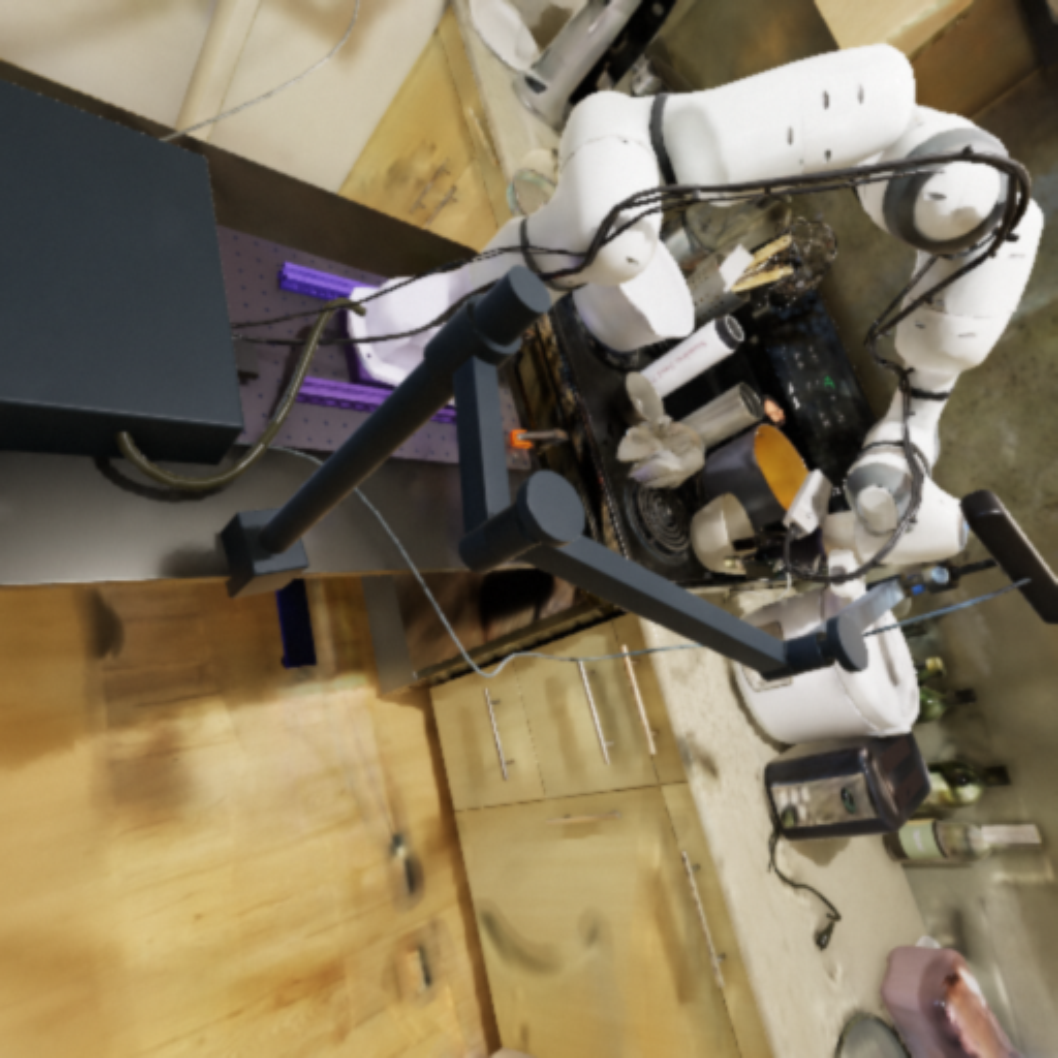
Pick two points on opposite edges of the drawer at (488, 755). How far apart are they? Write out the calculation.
Physical size ≈ 30.2 cm
Edge pixels: (469, 673), (500, 803)
Size in pixels = √((500 - 469)² + (803 - 673)²) = 134 px
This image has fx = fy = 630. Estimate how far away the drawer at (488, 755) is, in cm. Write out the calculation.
Depth = focal length · physical size / size in pixels = 630 · 30.2 / 134 = 142.0 cm
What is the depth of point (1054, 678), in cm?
117.9
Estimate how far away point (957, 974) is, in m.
1.085
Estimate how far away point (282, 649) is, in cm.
154.0
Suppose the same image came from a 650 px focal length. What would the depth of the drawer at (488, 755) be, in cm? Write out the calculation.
Depth = focal length · physical size / size in pixels = 650 · 30.2 / 134 = 146.5 cm
